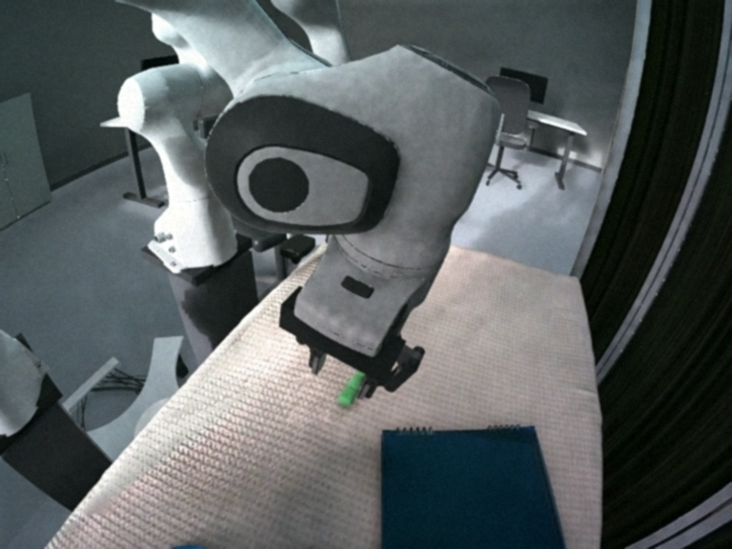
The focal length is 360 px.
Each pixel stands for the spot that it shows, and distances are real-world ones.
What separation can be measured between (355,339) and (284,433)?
10.55 inches

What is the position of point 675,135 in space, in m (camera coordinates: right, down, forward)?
(0.801, -0.359, 0.629)

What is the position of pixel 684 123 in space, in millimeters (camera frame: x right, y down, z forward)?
(790, -374, 576)

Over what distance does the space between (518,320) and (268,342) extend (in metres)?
0.44

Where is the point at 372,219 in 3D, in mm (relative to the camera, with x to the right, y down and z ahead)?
(4, -31, 203)

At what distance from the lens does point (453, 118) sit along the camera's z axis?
174 mm

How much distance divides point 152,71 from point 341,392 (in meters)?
0.57

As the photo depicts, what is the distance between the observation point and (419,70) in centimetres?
16.4

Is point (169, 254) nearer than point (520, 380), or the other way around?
point (520, 380)

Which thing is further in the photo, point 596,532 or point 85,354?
point 85,354

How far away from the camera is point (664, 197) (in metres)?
0.68

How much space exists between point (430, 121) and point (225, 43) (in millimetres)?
176

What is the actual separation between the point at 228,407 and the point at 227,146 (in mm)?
380

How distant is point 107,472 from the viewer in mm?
324

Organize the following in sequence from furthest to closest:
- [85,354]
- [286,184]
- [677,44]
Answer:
[85,354], [677,44], [286,184]

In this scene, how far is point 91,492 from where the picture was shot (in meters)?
0.29

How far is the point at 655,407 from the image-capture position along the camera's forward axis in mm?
554

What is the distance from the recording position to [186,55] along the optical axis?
488mm

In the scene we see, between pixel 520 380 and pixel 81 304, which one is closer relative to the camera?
pixel 520 380

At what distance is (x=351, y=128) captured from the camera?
0.17 metres

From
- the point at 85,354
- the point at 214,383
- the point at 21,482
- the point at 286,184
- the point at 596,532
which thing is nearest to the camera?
the point at 286,184

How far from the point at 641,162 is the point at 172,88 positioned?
123.5 cm

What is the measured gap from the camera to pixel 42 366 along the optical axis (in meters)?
0.40
